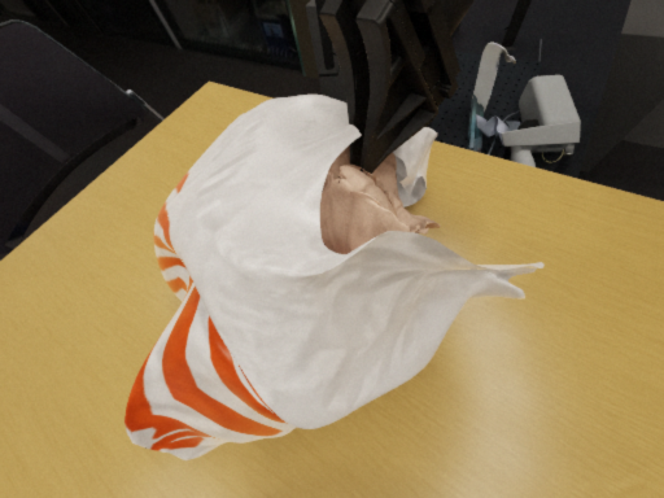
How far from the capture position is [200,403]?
6.88 inches

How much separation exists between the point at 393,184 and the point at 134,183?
0.531 metres

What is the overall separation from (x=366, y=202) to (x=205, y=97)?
0.650 meters

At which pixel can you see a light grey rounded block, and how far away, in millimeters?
[547, 126], 513 millimeters

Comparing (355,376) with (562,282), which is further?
(562,282)

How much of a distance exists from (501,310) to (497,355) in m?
0.056

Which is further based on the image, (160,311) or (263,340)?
(160,311)

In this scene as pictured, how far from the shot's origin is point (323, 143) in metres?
0.198

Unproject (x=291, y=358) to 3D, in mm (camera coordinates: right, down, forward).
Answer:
(-21, 57, 134)

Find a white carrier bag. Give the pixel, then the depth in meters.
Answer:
(244, 331), 0.130 meters

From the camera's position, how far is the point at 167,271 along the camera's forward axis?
0.256 metres

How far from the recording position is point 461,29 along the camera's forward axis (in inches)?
33.41

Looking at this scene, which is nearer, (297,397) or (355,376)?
(297,397)

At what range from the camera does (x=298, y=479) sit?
0.895 ft

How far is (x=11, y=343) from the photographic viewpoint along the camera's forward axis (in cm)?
40.0

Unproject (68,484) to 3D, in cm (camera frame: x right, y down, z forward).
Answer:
(-31.1, 27.7, 30.1)

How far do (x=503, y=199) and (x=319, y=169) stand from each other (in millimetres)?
350

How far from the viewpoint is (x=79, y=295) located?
16.62 inches

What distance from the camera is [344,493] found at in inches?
10.33
